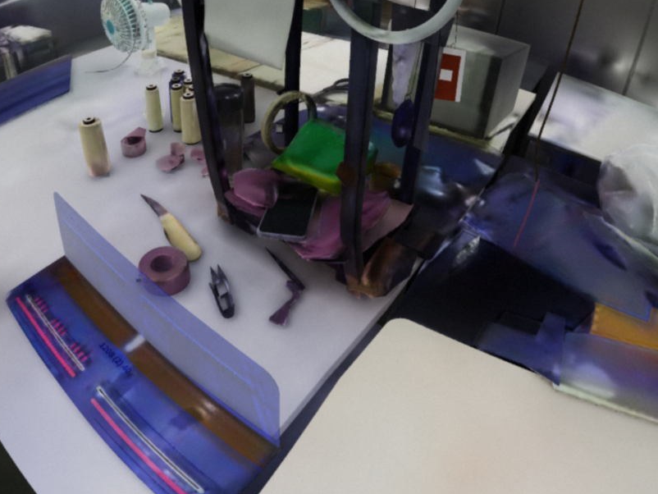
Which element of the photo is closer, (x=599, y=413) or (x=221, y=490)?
(x=221, y=490)

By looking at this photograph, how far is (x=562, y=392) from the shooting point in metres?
0.542

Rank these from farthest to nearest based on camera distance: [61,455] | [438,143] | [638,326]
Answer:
[438,143] > [638,326] > [61,455]

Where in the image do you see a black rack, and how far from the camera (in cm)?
(220, 8), 45.7 cm

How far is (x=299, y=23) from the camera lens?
2.262 feet

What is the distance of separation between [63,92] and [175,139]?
0.572m

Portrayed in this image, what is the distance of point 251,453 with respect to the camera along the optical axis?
47.3 cm

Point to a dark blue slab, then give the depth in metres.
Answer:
(12, 95), 1.152 metres

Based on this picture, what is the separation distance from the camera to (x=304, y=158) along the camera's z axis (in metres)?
0.719

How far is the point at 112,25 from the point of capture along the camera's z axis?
1.118 meters

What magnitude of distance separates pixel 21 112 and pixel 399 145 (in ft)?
3.914

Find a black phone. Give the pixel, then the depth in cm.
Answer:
(277, 221), 66.8 cm

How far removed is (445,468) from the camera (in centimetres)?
46.9

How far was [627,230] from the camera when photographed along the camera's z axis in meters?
0.799

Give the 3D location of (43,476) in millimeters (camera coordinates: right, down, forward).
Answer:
(-354, 288, 407)

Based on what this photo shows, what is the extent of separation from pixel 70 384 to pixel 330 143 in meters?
0.565

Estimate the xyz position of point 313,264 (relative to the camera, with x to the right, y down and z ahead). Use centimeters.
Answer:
(-2.5, 2.9, 72.2)

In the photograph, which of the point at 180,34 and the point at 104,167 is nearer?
the point at 104,167

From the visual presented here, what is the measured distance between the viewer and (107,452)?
45.0 centimetres

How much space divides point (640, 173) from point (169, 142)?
3.786 ft
